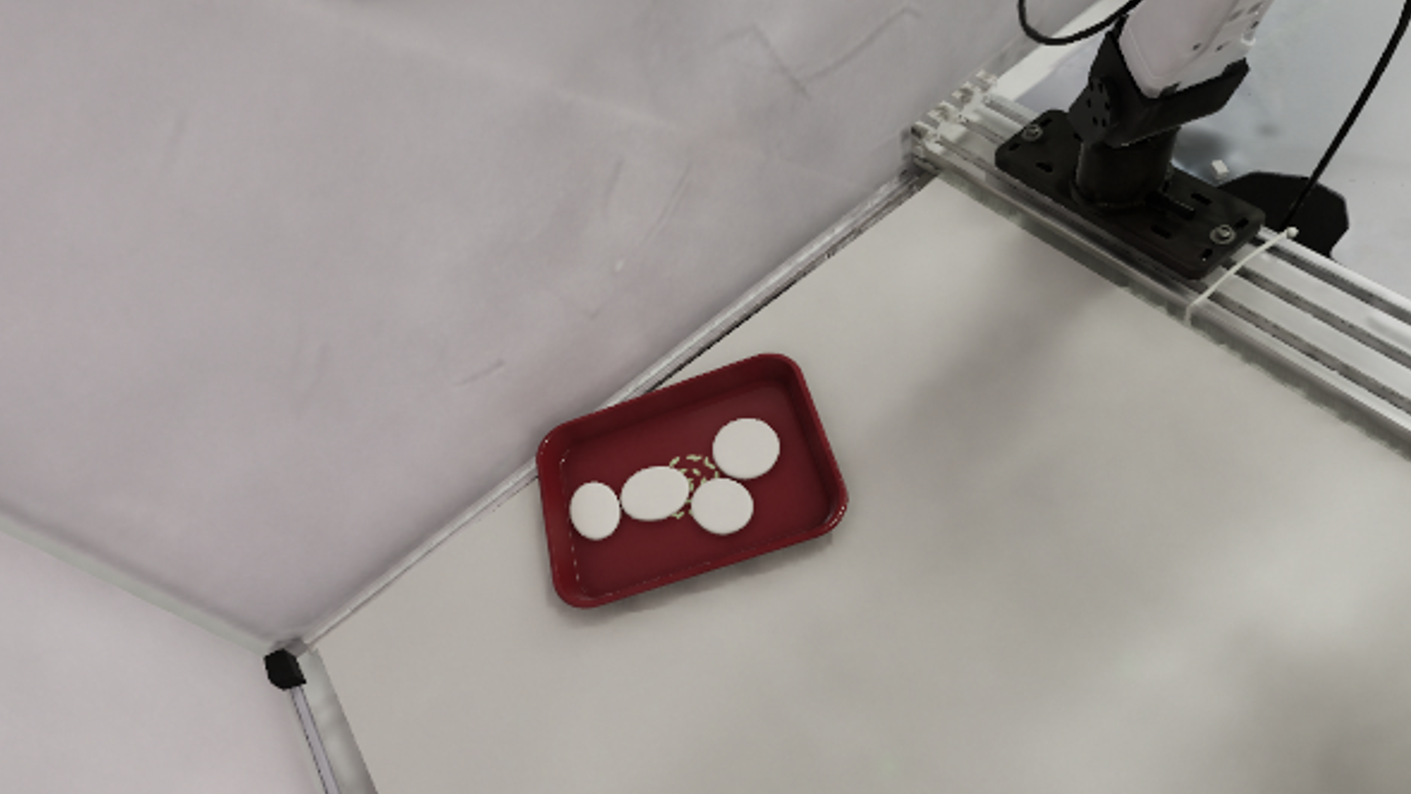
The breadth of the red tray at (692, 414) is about 9.4 in.
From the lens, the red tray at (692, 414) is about 28.1 in away.
